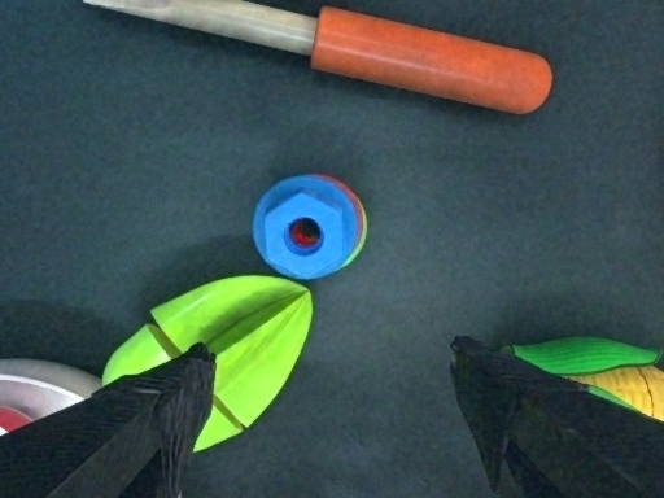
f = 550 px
what depth is the orange screwdriver located at 343,44 at
Give it in millimetres. Leave out the unit. -> 173
Which is the more distant of the point at 576,441 and the point at 367,48? -> point at 367,48
Does the point at 29,161 sit beyond the 500 mm mark from the camera? Answer yes or no. -> no
Tell me which of the point at 531,283 and the point at 287,272 sits nearer to the lens. -> point at 287,272
What's the depth to the point at 187,92? Give it in millimetres. Leave out the unit. -> 196
Depth of the point at 1,257 from the viewer? Give it in millimetres. Leave out the unit. -> 211
